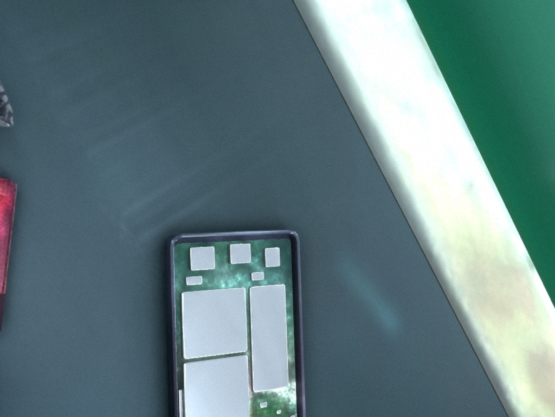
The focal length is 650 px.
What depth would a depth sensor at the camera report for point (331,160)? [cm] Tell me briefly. The camera depth at point (331,160) is 26.0 cm.
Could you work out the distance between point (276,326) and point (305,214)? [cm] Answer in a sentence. A straight line from point (276,326) to point (305,214) would be 4.5 cm long.
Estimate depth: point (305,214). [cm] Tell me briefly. The z-distance from the camera to point (305,214) is 25.4 cm.
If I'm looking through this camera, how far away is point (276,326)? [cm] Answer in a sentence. From the viewpoint of this photo, point (276,326) is 23.8 cm away.
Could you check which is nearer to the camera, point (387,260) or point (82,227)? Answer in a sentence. From the camera's viewpoint, the closer of point (387,260) and point (82,227) is point (82,227).
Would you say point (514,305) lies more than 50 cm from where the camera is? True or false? false
